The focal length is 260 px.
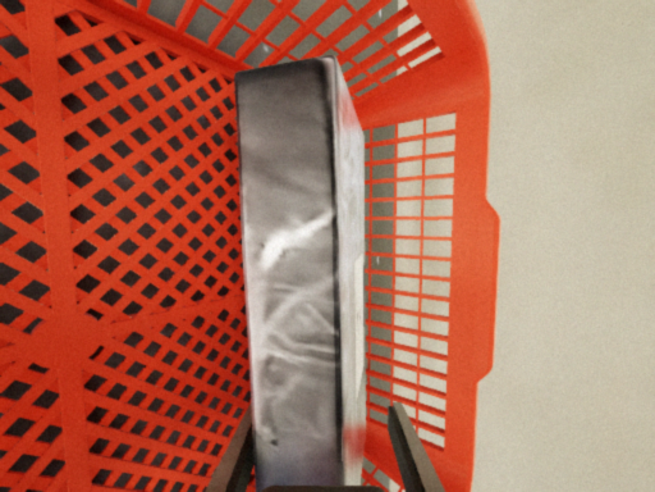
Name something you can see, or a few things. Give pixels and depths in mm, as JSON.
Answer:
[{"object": "red basket", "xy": [426, 95], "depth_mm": 149}]

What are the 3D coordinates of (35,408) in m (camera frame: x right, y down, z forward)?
(-0.094, 0.052, 0.083)

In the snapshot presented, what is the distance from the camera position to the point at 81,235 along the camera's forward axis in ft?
0.288

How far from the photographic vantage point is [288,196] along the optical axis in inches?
3.36

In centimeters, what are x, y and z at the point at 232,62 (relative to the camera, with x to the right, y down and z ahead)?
(-4.4, -8.5, 11.9)

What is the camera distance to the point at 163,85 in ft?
0.342

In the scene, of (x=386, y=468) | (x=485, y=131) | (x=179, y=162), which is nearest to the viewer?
(x=179, y=162)

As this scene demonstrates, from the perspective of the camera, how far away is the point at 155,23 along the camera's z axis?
9.6cm

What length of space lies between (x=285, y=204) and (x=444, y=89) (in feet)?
0.400

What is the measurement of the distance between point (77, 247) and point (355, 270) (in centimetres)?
10.4

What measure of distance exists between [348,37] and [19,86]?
0.197 metres

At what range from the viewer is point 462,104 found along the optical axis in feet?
0.466

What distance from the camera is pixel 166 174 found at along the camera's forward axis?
107mm

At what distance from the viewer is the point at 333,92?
0.079 m

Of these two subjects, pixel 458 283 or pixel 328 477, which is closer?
pixel 328 477

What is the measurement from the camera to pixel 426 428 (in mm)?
165

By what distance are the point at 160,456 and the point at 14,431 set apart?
55 mm

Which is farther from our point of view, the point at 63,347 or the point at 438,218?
the point at 438,218
